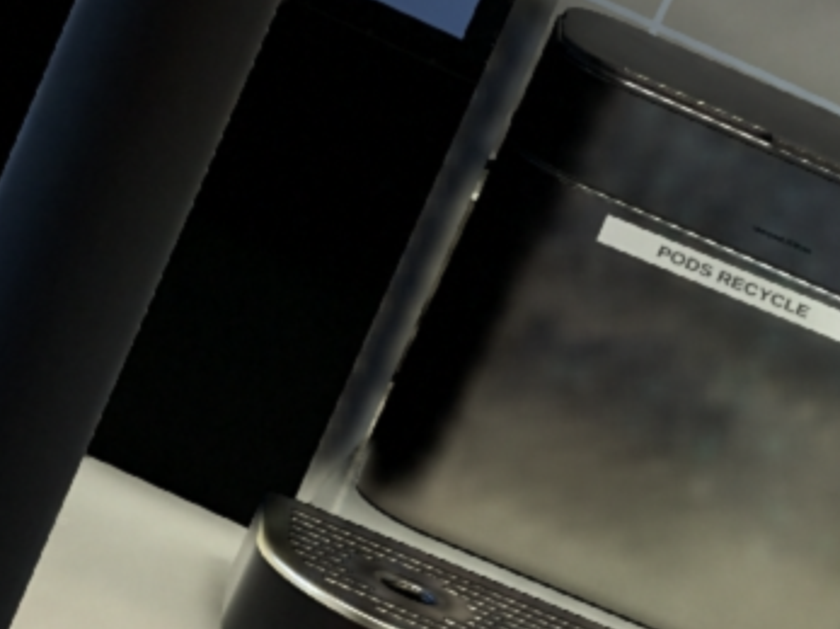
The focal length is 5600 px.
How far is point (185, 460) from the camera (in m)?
2.26
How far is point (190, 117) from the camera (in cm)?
112.3
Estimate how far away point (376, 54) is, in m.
2.22
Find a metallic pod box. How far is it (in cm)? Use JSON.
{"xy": [737, 250], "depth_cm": 234.5}
